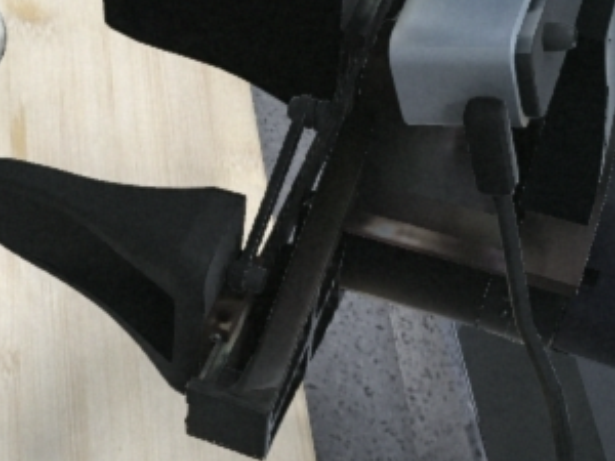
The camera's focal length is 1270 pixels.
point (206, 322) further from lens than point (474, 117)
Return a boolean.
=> True
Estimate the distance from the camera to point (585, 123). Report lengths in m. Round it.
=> 0.26 meters.
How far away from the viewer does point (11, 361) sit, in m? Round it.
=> 0.41 meters.
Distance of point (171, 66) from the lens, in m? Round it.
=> 0.51 meters.
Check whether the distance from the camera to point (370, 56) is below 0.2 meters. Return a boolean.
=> False
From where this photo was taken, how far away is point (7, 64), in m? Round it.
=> 0.49 meters.
